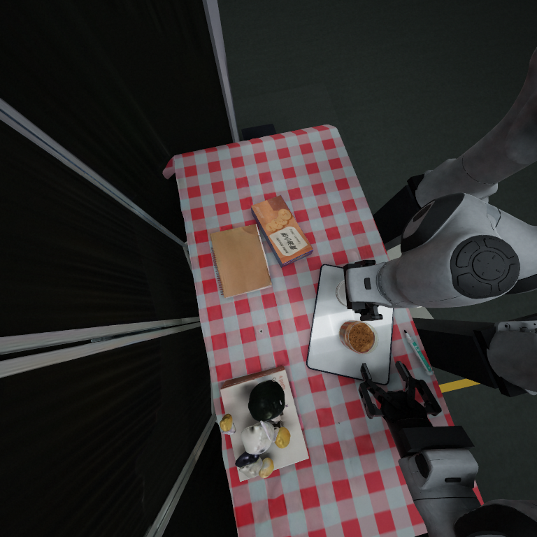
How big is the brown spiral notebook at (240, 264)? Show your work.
True size: about 20.8 cm
Edge pixels: (232, 228), (247, 292)
Size in the image = sqrt((247 - 232)^2 + (292 - 228)^2) = 66 px
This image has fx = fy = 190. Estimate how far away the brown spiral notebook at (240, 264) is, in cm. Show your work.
Depth = focal length * true size / size in the image = 190 * 20.8 / 66 = 59.9 cm
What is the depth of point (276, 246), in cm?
55.9
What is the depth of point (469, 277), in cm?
20.9
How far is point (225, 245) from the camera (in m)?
0.600
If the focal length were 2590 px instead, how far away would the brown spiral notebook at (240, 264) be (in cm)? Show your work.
Depth = focal length * true size / size in the image = 2590 * 20.8 / 66 = 816.2 cm
